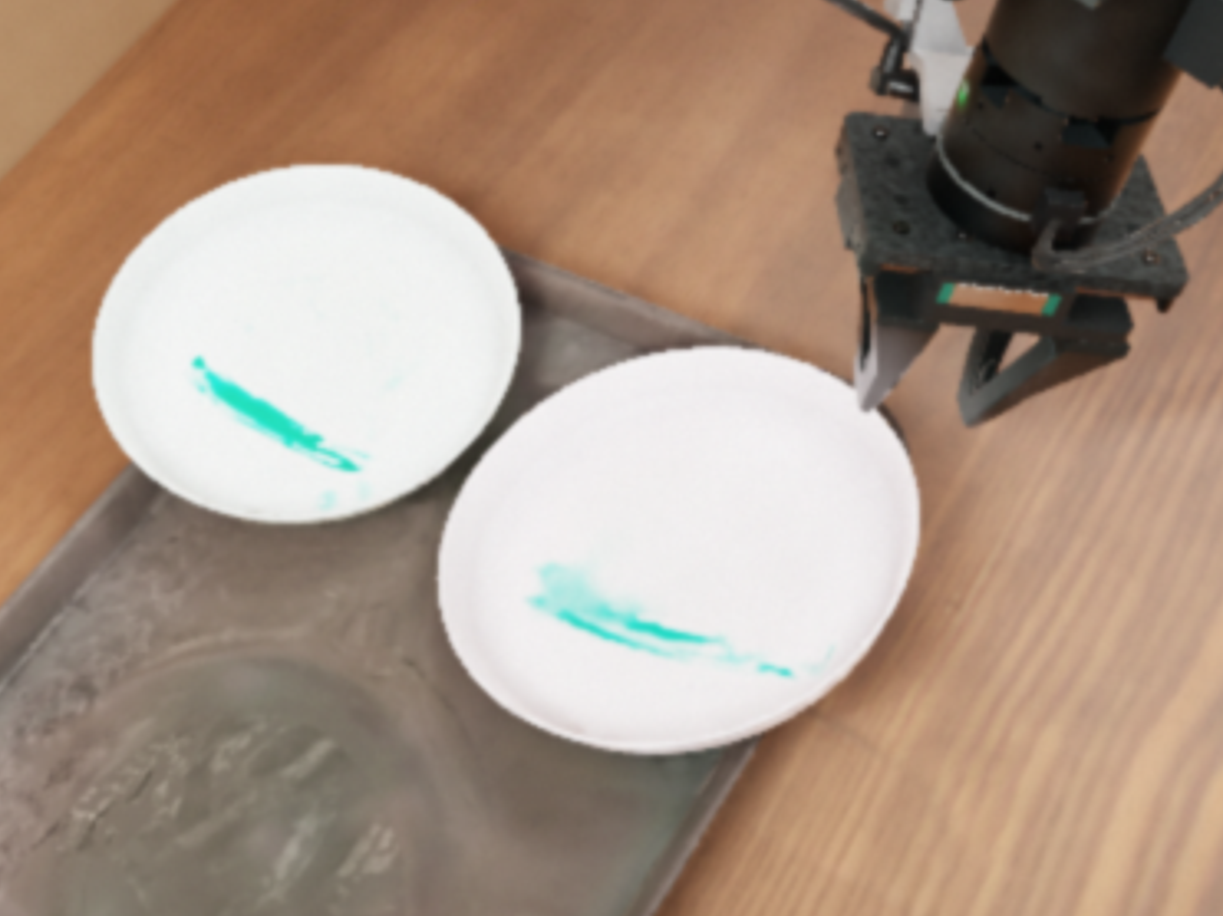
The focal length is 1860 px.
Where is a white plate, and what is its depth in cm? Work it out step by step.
Pixel: (773, 581)
Opposite edges: (441, 551), (915, 551)
Span in the image = 915 - 441 = 474 px
Physical span ~ 18.2 cm
Distance from the camera = focal length * physical span / span in the image = 1860 * 18.2 / 474 = 71.4 cm
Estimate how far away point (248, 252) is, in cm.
85.3
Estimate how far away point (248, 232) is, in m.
0.860
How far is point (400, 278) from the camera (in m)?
0.839
